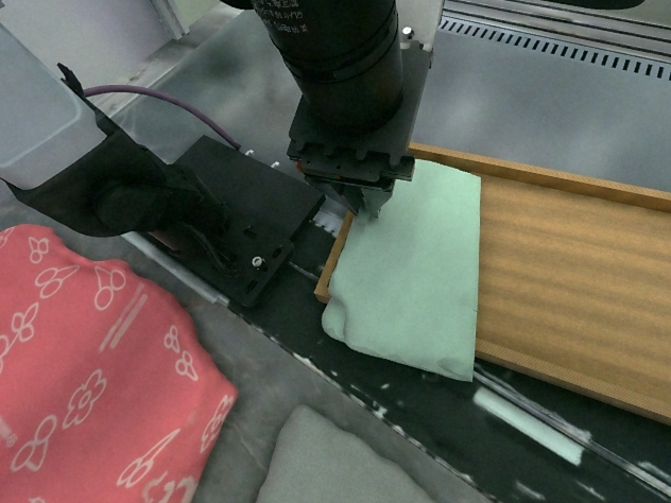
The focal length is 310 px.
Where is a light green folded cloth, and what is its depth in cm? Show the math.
Pixel: (397, 270)
Endpoints: (343, 249), (478, 277)
Size in pixels = √((478 - 343)² + (277 - 249)²) = 138 px
Physical size ≈ 10.9 cm
Depth = focal length · physical size / size in pixels = 310 · 10.9 / 138 = 24.5 cm
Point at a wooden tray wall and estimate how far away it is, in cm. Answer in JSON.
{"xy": [661, 201], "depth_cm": 26.7}
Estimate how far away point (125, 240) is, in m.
0.339
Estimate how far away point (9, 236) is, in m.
0.331
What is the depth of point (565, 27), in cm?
43.7
